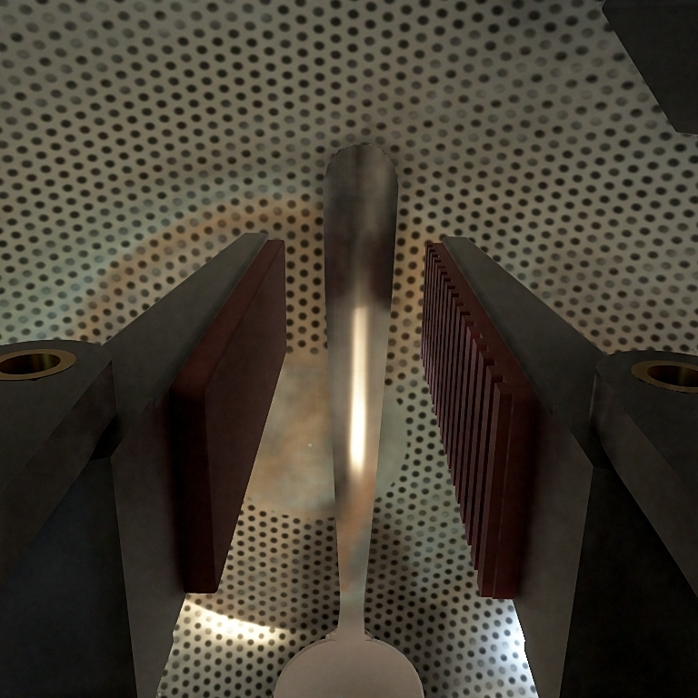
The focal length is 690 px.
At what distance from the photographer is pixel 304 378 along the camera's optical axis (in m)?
0.176

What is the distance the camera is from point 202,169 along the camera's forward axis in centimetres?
15.0

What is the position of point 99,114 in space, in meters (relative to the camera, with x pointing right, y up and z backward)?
(-0.048, 0.045, -0.134)

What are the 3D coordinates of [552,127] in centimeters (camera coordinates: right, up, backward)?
(3.8, 4.1, -13.0)

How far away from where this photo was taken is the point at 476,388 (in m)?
0.070

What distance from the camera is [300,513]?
0.196 meters

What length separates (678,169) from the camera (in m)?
0.125

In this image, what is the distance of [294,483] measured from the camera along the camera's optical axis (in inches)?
7.48

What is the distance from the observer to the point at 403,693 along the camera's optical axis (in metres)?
0.190

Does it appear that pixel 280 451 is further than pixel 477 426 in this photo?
Yes

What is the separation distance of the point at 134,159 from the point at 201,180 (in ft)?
0.048

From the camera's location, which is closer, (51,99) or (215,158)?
(51,99)

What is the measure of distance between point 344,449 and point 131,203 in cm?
7.2

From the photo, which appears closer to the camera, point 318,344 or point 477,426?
point 477,426

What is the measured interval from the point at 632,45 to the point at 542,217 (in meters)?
0.073

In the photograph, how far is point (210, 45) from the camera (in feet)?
0.406
